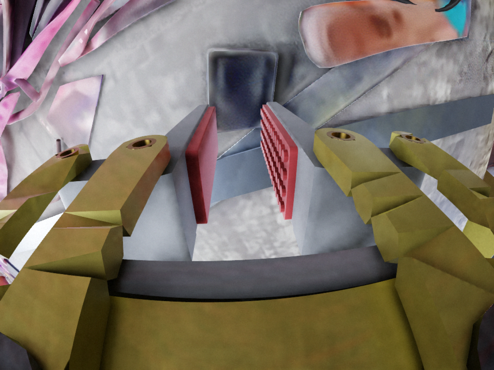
Compare the pale pink scrap near column 65, row 121 and the surface at column 250, row 145: which is nearer the fingertips?
the surface at column 250, row 145

gripper pushed 1 cm where it points... still short of the surface at column 242, row 171? True or false?
true

You're trying to reach the surface at column 171, row 1. Move left or right?
left

